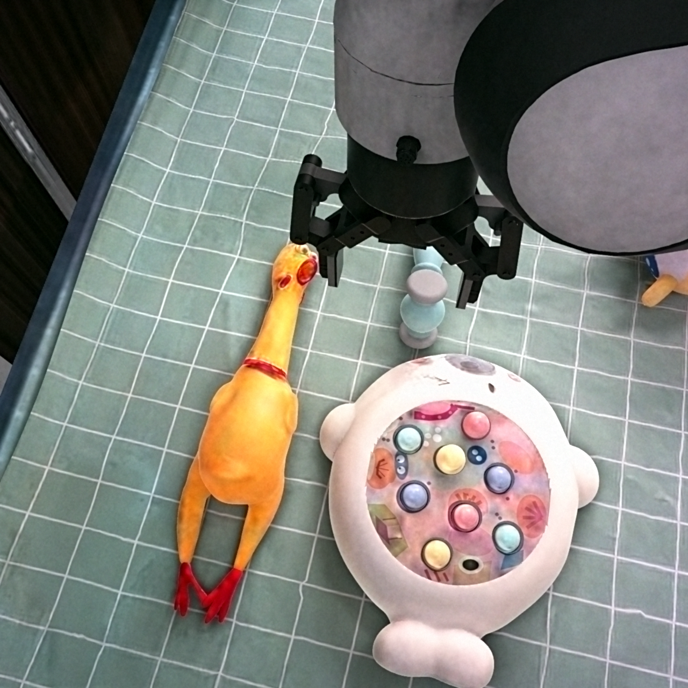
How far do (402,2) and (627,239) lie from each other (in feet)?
0.437

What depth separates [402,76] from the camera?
28.4 cm

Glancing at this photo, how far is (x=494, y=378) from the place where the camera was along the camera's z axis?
566 mm

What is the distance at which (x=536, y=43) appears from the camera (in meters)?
0.173

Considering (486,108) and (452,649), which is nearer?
(486,108)

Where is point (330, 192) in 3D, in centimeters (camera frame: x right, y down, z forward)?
(-0.8, -9.2, 41.0)

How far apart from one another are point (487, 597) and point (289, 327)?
0.269 meters

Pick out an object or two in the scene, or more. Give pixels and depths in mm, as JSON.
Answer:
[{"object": "light blue toy hammer", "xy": [416, 324], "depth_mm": 574}, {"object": "yellow rubber chicken", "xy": [230, 448], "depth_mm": 511}]

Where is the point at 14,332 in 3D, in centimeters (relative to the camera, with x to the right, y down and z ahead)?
(-51.8, -1.7, 106.2)

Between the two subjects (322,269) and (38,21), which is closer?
(322,269)

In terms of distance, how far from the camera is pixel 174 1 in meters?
0.785

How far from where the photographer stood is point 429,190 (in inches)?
13.71

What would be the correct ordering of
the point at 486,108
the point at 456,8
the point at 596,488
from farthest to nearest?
1. the point at 596,488
2. the point at 456,8
3. the point at 486,108

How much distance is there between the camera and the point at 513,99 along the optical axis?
18.1cm

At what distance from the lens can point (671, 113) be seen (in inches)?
6.44

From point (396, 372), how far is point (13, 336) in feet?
2.440

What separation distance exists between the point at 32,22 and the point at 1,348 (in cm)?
46.6

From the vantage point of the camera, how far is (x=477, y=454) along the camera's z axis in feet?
1.733
